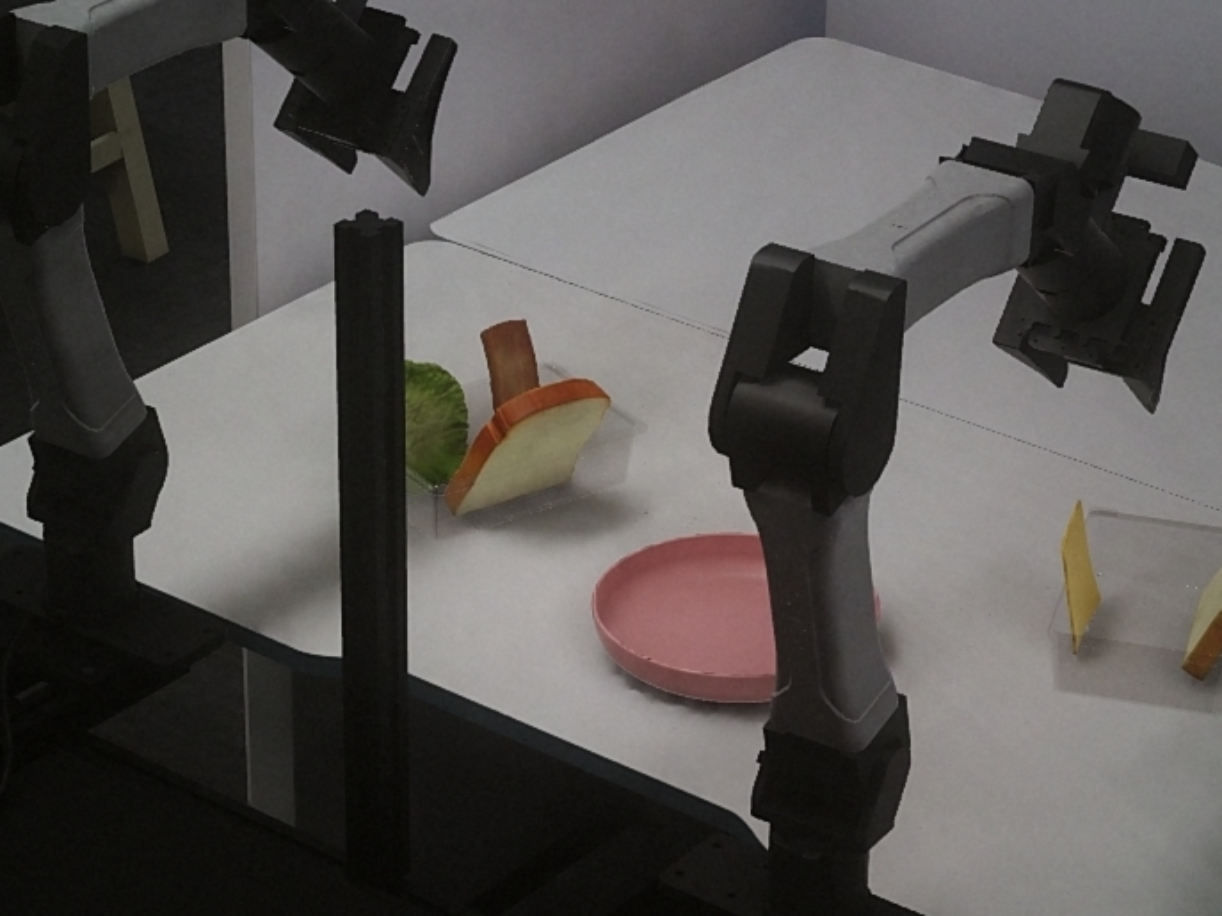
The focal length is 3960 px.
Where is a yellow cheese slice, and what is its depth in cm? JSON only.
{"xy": [1073, 552], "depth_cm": 284.1}
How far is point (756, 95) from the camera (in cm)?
374.5
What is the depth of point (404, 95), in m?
2.85
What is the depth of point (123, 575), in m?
2.75
